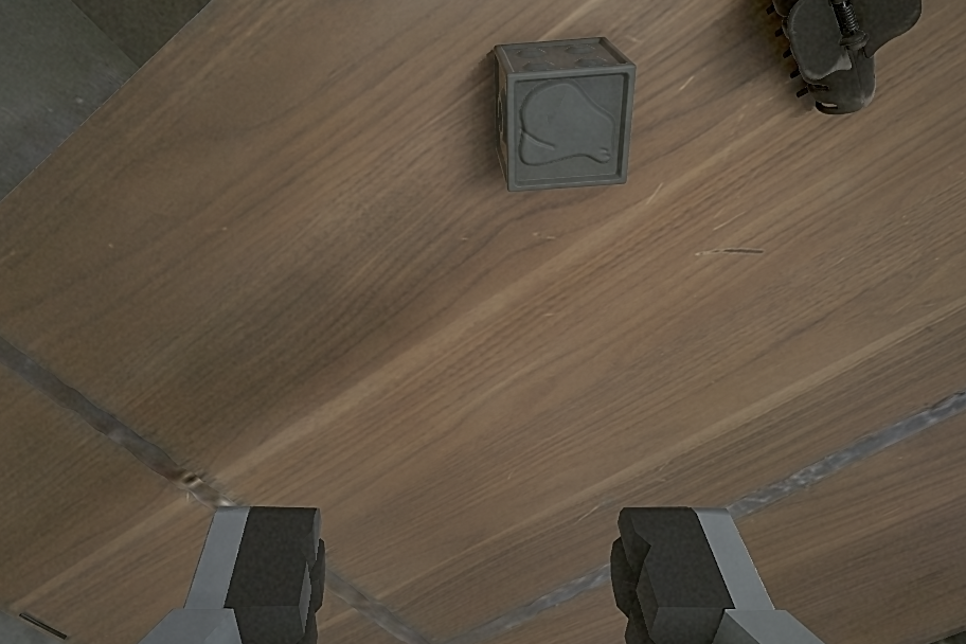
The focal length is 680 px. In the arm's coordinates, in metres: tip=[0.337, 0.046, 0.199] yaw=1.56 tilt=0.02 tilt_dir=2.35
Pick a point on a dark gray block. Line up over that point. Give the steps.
Dark gray block: at (549, 130)
Spot straight below the gripper: (432, 74)
Gap right in the image ≈ 0.049 m
Gap up in the image ≈ -0.010 m
Image right, in the arm's axes = (cos(yaw), sin(yaw)) = (cos(1.56), sin(1.56)) = (0.011, 1.000)
Image up, in the arm's axes = (-sin(yaw), cos(yaw)) = (-1.000, 0.011)
Move = gap right * image right + gap up * image up = 0.049 * (0.011, 1.000) + (-0.010) * (-1.000, 0.011) = (0.011, 0.049) m
Target = tip + move = (0.337, 0.046) + (0.011, 0.049) = (0.348, 0.095) m
Length of the move = sqrt(0.011^2 + 0.049^2) = 0.050 m
Lined up before the move (within 0.02 m)? 0.050 >= 0.02, so no
